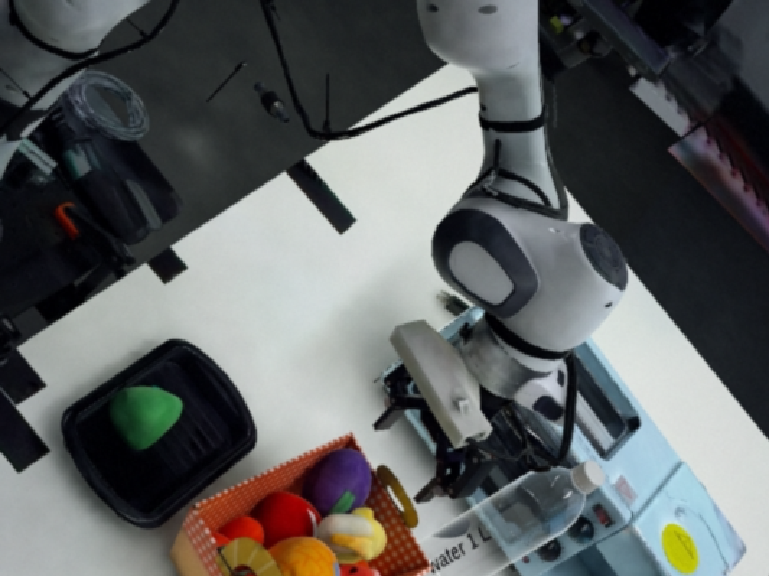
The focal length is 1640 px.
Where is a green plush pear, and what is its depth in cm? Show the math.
Location: (132, 422)
Edges: (118, 435), (164, 389)
Size in the image = sqrt((164 - 118)^2 + (435 - 389)^2) = 65 px
Physical size ≈ 6.7 cm
Depth = focal length * physical size / size in the image = 1640 * 6.7 / 65 = 169.0 cm
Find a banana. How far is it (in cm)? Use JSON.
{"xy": [351, 544], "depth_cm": 173.0}
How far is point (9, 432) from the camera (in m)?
1.658
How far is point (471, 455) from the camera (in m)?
1.628
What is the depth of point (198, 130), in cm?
333.6
